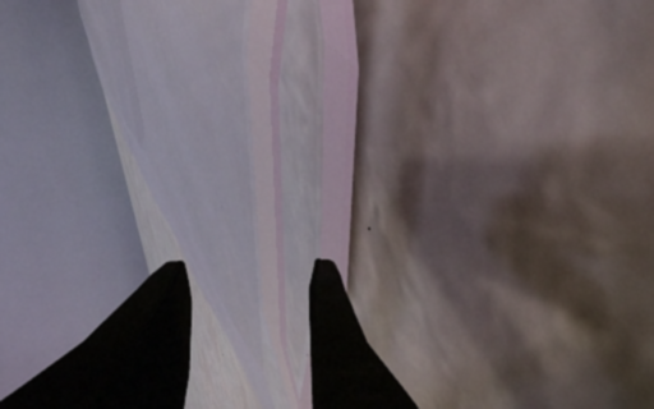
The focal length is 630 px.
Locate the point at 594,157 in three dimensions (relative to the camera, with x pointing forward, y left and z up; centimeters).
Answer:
(9.1, -3.9, 0.7)

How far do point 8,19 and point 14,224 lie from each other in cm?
20.8

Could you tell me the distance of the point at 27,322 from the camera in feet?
2.31

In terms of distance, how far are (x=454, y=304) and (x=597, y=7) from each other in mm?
72

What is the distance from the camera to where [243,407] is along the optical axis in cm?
40.3

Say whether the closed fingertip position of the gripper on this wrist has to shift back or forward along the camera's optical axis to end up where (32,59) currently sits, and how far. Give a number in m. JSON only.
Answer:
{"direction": "forward", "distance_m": 0.470}

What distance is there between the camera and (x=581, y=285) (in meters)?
0.10

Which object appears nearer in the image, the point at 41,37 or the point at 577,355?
the point at 577,355

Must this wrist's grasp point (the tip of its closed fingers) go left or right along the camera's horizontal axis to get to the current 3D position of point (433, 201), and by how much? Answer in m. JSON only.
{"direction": "right", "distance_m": 0.038}

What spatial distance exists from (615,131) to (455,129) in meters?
0.04

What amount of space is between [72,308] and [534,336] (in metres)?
0.70

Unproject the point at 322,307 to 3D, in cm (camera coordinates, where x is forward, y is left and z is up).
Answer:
(11.1, 0.1, -1.8)

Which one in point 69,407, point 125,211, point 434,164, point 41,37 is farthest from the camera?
point 125,211

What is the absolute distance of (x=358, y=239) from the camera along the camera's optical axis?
6.76 inches

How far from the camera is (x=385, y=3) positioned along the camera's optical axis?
0.13 metres

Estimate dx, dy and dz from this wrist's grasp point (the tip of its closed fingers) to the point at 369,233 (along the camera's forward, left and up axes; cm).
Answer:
(2.7, -2.7, 1.0)

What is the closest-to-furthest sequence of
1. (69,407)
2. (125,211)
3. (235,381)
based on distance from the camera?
(69,407), (235,381), (125,211)

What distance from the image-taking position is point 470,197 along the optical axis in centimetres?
12.0

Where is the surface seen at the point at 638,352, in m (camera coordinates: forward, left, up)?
(0.094, -0.046, -0.022)

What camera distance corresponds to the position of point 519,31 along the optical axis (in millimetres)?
97

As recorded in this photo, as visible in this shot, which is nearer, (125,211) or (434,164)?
(434,164)

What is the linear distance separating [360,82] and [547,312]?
67 millimetres

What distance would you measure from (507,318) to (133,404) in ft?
0.23

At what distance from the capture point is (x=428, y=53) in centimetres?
11.9

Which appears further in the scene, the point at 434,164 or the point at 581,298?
the point at 434,164

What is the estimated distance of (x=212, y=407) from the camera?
0.54 m

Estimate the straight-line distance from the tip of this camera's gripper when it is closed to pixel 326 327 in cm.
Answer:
3.6
